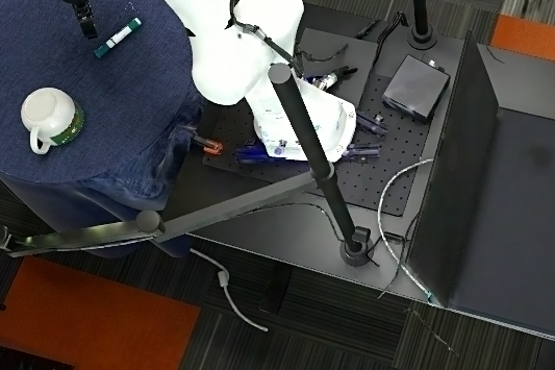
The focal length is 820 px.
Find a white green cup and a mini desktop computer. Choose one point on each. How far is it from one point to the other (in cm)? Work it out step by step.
White green cup: at (47, 114), depth ≈ 181.3 cm
Mini desktop computer: at (424, 94), depth ≈ 175.5 cm
Gap across the image ≈ 83.5 cm
Depth gap = 181.3 - 175.5 = 5.8 cm
Total distance = √(gap across the image² + depth gap²) = √(83.5² + 5.8²) = 83.7 cm
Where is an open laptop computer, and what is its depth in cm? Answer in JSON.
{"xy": [497, 264], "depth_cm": 163.3}
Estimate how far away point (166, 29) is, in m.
1.960
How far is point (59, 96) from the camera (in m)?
1.832
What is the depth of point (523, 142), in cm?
171.5
